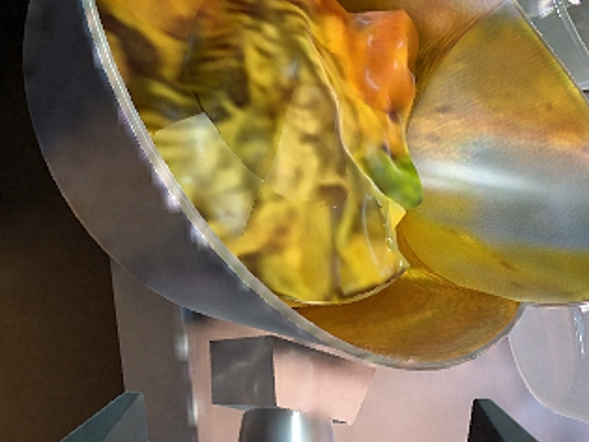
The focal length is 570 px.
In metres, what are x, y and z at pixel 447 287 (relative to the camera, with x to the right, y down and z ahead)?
(0.060, 0.025, 0.222)

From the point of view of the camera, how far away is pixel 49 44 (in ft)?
0.454

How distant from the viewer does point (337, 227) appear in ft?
0.710

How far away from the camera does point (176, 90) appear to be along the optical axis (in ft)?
0.614

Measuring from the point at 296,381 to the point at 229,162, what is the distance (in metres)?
0.073

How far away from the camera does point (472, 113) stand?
284 millimetres

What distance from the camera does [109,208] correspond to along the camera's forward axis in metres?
0.151

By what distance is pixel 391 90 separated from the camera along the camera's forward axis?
0.275 metres

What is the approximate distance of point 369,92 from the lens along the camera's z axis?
0.269 metres

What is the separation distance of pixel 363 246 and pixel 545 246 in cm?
10.4

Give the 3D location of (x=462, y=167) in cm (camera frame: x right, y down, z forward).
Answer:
(8.7, -2.8, 28.7)

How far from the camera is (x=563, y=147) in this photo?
0.941 ft

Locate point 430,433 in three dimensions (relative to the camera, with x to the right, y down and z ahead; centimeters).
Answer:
(6.8, 10.2, 29.2)

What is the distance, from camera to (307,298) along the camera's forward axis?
187mm
